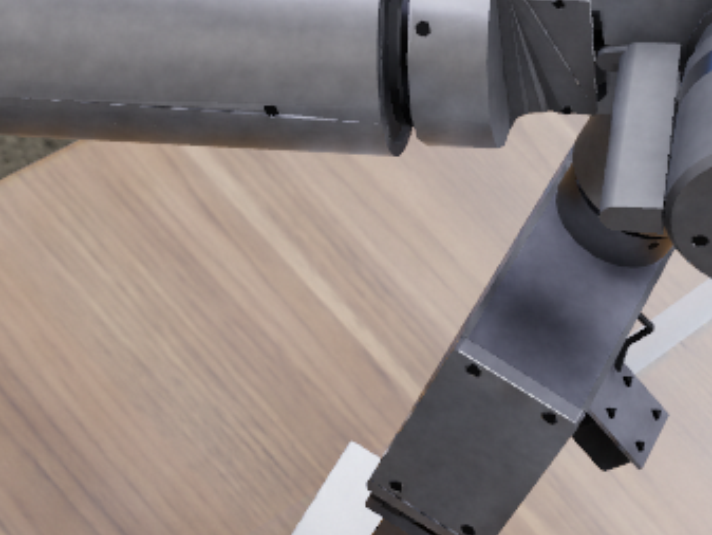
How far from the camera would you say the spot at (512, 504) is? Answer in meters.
0.791 m.
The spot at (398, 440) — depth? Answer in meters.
0.795 m.
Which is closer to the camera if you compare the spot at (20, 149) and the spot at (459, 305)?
The spot at (459, 305).
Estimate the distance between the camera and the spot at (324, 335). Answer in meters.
1.101 m.
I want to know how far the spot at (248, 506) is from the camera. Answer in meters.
1.038 m.
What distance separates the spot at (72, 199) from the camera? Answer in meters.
1.099 m.
